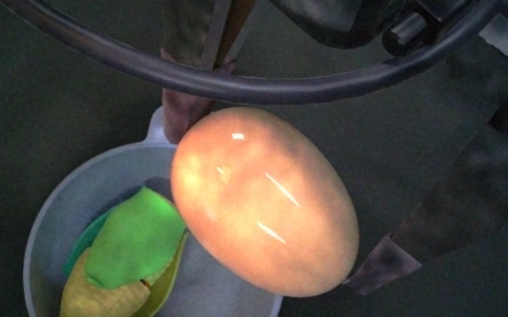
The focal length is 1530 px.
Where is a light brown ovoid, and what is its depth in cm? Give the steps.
Location: (246, 195)
Opposite edges: (190, 127), (343, 280)
Size in the image = √((343 − 190)² + (280 − 127)²) = 216 px
Physical size ≈ 6.0 cm
Distance from the camera = focal length × physical size / size in the image = 1530 × 6.0 / 216 = 42.5 cm
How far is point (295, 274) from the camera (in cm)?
41.7
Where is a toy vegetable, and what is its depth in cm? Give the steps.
Location: (114, 263)
Opposite edges: (105, 289), (164, 199)
Size in the image = √((164 − 105)² + (289 − 199)²) = 108 px
Physical size ≈ 5.2 cm
Distance from the camera = focal length × physical size / size in the image = 1530 × 5.2 / 108 = 73.7 cm
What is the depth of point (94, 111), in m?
0.768
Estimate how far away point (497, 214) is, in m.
0.380
